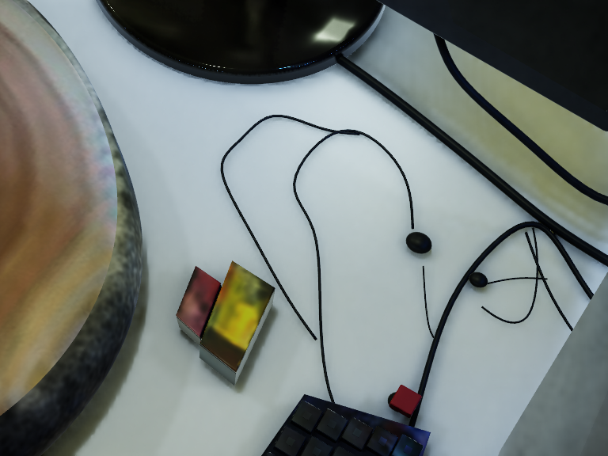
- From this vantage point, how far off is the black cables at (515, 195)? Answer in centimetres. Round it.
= 86
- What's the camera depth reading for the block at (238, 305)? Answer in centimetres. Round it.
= 78
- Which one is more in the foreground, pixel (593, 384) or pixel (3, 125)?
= pixel (593, 384)
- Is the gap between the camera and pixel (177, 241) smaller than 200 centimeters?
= Yes.
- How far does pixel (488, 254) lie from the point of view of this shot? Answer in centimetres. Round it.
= 84
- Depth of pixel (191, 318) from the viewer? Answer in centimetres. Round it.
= 78
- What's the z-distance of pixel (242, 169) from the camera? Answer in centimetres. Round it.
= 86
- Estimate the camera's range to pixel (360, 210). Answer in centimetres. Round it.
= 85
